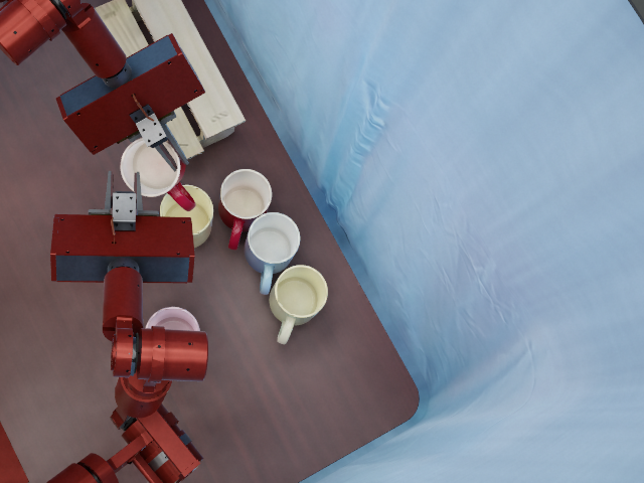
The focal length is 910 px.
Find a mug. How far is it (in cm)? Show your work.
Pixel: (299, 301)
Edges: (274, 283), (310, 319)
Size in pixels = sqrt((310 - 274)**2 + (319 - 283)**2) = 51 px
True size ~ 7.8 cm
Distance = focal length * true size / size in pixels = 910 * 7.8 / 51 = 139.2 cm
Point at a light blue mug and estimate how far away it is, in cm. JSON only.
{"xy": [268, 257], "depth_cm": 147.7}
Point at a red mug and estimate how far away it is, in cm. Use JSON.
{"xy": [252, 201], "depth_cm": 149.4}
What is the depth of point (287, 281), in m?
1.472
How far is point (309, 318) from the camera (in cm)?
140.5
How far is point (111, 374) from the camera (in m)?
1.416
